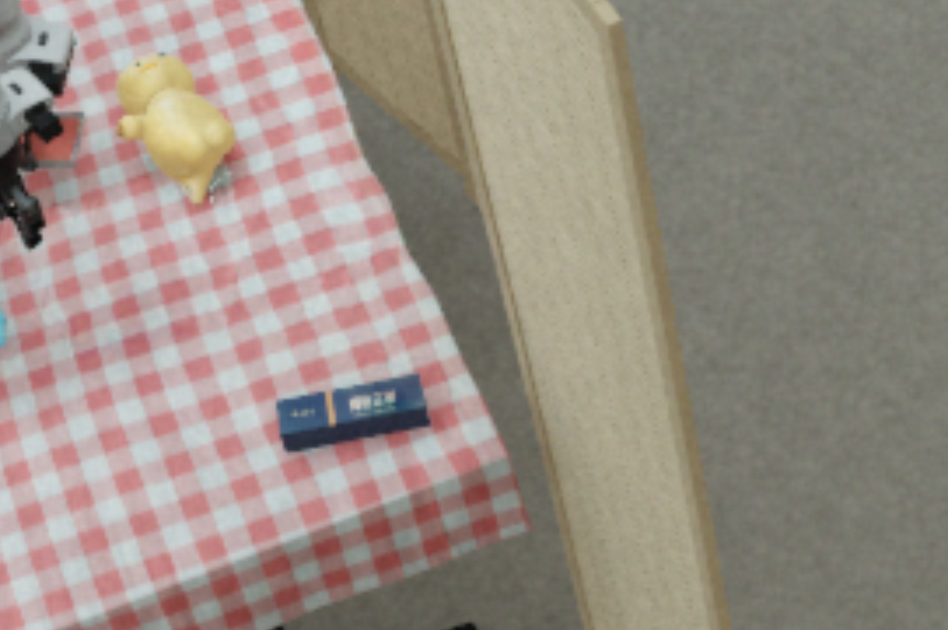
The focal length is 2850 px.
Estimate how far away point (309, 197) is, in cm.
357.2
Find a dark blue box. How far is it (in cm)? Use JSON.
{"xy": [323, 425], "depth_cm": 329.2}
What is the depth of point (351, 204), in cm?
355.0
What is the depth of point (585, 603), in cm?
367.3
